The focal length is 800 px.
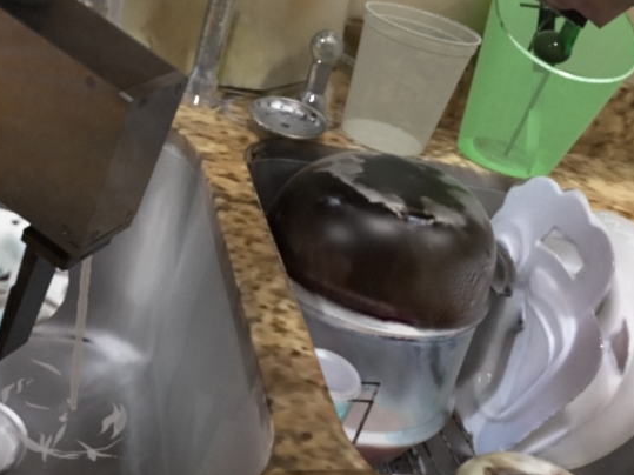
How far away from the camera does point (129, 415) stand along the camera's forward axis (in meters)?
0.71

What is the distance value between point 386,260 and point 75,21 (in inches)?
13.11

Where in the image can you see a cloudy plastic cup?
[427,53]

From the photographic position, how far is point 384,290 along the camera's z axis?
0.61 meters

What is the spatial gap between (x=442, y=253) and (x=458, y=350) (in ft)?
0.32

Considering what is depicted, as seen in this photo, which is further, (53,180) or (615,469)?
(615,469)

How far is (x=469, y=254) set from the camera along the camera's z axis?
0.64m

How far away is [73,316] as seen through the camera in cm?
78.6

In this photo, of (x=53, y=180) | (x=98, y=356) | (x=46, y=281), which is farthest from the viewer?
(x=98, y=356)

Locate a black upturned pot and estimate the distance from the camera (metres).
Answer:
(387,251), 0.610 metres

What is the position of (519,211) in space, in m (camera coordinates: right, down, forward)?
(0.192, -0.022, 0.790)

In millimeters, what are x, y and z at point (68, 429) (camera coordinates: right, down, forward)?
(-219, 170, 671)

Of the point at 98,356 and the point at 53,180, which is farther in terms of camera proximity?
the point at 98,356

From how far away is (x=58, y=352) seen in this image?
0.76m

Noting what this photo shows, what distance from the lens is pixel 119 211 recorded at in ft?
1.17

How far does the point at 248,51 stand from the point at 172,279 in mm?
241

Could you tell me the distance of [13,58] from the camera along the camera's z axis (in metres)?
0.32

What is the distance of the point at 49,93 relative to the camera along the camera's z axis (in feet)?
1.04

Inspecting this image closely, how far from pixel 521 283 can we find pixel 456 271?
0.16 metres
